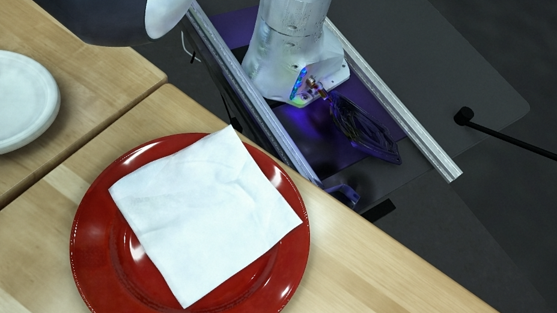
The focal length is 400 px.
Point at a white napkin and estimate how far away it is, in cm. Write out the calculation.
Pixel: (210, 208)
Edges: (144, 250), (260, 168)
Size in pixels = sqrt((260 - 144)^2 + (250 - 168)^2) = 142 px
Physical size: about 16.2 cm
Depth = focal length * physical size / size in pixels = 400 * 16.2 / 142 = 45.6 cm
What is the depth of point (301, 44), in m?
0.647
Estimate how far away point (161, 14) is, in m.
0.217
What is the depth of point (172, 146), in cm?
49.7
